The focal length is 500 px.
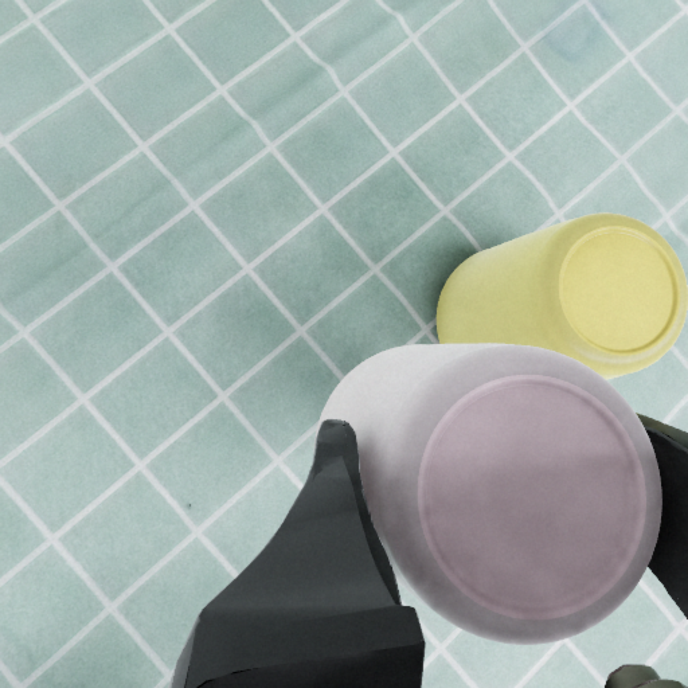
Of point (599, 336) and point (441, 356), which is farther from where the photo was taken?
point (599, 336)

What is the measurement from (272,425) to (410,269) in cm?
10.0

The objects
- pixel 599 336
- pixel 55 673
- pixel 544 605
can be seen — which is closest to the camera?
pixel 544 605

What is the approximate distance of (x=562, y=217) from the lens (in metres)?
0.26

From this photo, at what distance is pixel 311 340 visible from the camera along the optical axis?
0.24m

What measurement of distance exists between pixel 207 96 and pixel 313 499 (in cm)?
22.8

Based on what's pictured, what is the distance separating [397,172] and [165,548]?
0.21m

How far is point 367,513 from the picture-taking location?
7.4 centimetres

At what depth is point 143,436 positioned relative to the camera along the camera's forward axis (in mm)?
225

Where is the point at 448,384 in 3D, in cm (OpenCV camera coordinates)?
(2.0, 0.8, 9.4)

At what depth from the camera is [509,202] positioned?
255 mm

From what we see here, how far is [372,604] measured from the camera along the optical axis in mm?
48

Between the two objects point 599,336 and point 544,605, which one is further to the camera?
point 599,336

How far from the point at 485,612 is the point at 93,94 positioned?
0.866 ft

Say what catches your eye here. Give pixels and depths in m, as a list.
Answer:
- pink cup (485,499): 0.093 m

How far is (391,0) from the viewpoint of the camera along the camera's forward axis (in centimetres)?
25.7

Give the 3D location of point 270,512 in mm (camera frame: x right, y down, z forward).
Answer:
(-34, 77, 229)

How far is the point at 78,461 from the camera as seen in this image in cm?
22.1
